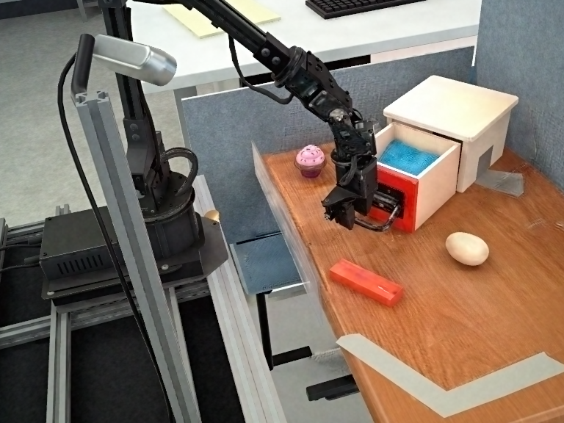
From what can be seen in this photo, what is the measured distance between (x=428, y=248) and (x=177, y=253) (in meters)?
0.332

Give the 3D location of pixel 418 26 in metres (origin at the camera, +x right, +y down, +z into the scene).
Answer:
(0.309, -0.416, 1.326)

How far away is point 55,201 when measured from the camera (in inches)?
86.01

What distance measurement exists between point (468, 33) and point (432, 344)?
0.898m

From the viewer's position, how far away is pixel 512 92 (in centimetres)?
94.3

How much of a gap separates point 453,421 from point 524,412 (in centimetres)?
7.2

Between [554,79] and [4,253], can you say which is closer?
[554,79]

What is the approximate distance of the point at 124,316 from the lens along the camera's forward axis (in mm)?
790

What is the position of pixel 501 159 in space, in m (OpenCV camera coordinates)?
(0.355, -0.084, 0.947)

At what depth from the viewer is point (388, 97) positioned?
1033mm

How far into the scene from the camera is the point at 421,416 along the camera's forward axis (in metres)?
0.588

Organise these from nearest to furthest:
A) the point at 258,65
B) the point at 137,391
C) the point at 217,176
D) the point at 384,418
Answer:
1. the point at 384,418
2. the point at 137,391
3. the point at 217,176
4. the point at 258,65

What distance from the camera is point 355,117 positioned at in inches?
27.73

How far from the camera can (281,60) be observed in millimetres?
632

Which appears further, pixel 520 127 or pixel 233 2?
pixel 233 2

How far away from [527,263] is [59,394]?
579mm

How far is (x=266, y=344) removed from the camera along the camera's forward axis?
1.415 meters
